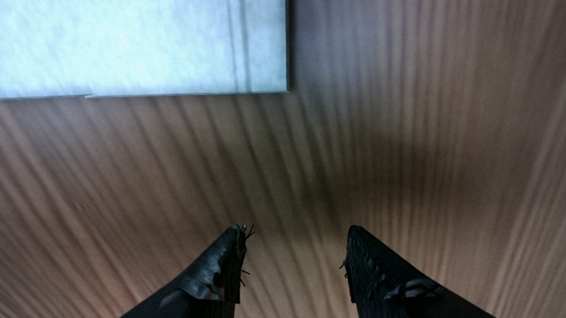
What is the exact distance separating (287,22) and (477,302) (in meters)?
0.198

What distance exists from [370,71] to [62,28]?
10.5 cm

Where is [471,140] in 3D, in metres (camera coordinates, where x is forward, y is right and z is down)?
(0.117, 0.081, -0.008)

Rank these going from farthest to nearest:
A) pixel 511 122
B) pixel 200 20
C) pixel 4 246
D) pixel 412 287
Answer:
pixel 4 246 → pixel 511 122 → pixel 200 20 → pixel 412 287

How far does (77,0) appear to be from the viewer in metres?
0.084

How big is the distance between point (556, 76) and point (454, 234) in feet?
0.270

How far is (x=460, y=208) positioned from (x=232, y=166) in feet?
0.370

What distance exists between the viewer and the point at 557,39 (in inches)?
3.89

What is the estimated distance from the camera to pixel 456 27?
0.096 meters

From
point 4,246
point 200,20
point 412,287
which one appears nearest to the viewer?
point 412,287

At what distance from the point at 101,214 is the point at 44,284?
0.216 feet

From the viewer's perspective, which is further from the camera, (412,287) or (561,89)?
(561,89)

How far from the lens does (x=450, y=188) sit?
12.8cm

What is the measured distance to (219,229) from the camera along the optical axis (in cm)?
13.5

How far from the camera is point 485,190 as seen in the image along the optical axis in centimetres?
12.9

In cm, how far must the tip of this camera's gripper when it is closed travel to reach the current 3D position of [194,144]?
5.6

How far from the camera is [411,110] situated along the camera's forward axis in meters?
0.109

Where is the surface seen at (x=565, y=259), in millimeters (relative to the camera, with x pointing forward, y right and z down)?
(154, 160, 57)

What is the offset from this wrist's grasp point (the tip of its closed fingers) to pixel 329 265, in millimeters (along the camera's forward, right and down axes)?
(54, 22, 30)

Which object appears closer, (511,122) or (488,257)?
(511,122)

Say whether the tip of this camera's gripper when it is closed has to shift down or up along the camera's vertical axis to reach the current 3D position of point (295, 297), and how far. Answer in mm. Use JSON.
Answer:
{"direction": "down", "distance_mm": 53}

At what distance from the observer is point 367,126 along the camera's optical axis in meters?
0.112

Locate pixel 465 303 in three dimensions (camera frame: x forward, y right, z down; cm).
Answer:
(5.0, 3.4, 2.7)

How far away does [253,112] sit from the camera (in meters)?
0.108

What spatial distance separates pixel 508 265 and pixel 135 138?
206 millimetres

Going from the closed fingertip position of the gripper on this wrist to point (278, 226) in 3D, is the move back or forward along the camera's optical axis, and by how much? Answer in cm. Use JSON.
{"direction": "forward", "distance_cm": 3.9}

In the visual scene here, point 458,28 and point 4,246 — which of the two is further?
point 4,246
